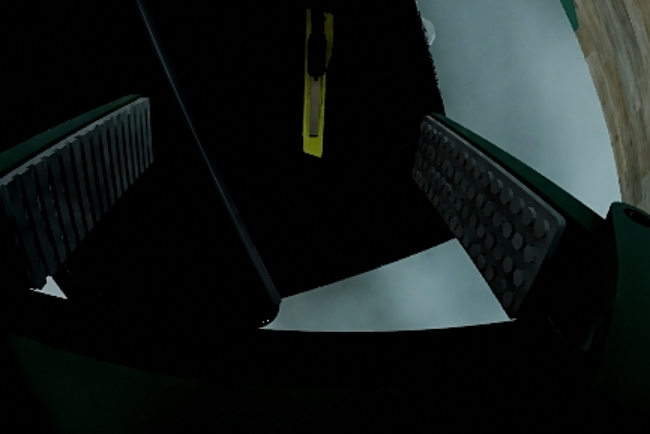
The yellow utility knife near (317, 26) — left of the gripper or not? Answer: no
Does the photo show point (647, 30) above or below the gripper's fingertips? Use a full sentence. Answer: Point (647, 30) appears above the gripper's fingertips in the photo.
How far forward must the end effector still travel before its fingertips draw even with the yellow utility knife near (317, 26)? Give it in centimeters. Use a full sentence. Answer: Measured along the approach axis, the fingertips are short of the yellow utility knife near (317, 26) by 9.4 cm.
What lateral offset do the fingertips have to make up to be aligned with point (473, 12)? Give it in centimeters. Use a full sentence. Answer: Measured sideways from the fingers, the position of point (473, 12) is 12.7 cm right.
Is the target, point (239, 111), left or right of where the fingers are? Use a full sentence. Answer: Relative to the gripper, point (239, 111) is on the left.
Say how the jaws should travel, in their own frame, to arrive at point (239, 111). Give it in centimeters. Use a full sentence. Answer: Using the gripper's own axes, the move from the fingertips to point (239, 111) is 3.0 cm left, 1.8 cm down and 9.9 cm forward.
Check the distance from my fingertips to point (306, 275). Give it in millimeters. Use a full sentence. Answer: The gap between the jaw tips and point (306, 275) is about 128 mm.
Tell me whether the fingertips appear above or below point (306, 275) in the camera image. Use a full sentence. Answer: The fingertips appear above point (306, 275) in the camera image.
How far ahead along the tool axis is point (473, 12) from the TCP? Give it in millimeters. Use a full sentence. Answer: Projected onto the approach axis, the distance from the fingertips to point (473, 12) comes to 107 mm.
